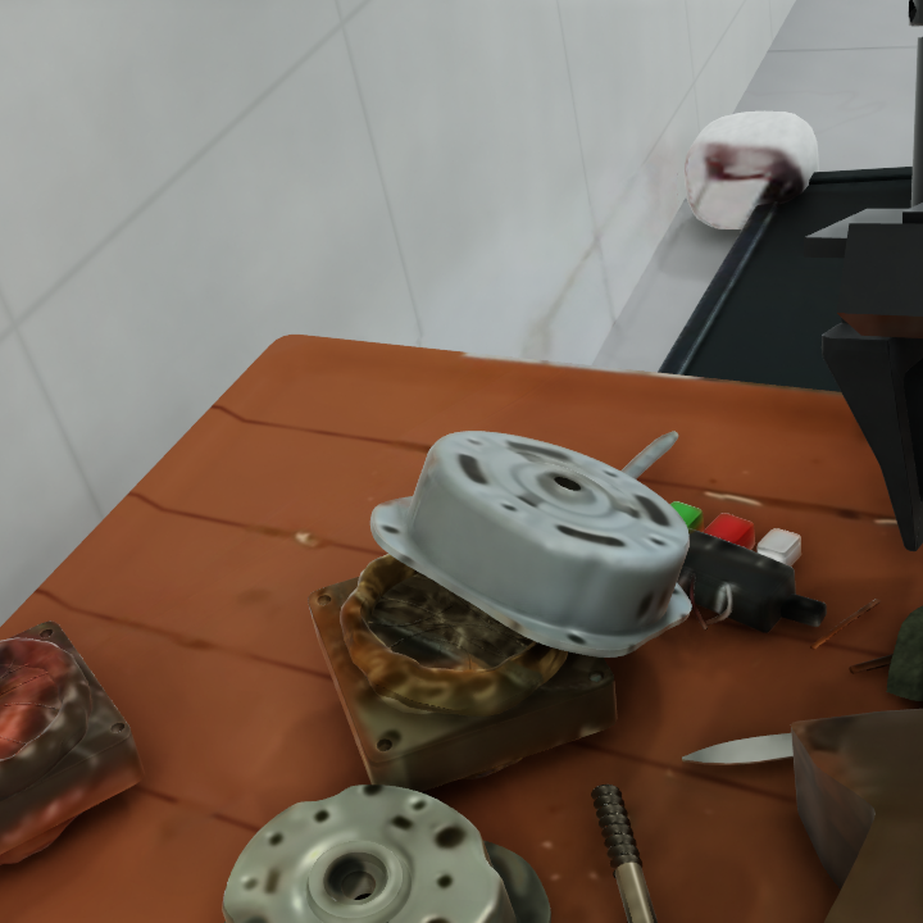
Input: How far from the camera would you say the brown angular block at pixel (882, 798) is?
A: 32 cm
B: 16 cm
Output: A: 32 cm
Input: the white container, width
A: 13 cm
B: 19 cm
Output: A: 13 cm
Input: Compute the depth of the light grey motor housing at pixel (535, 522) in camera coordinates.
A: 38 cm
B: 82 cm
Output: A: 38 cm
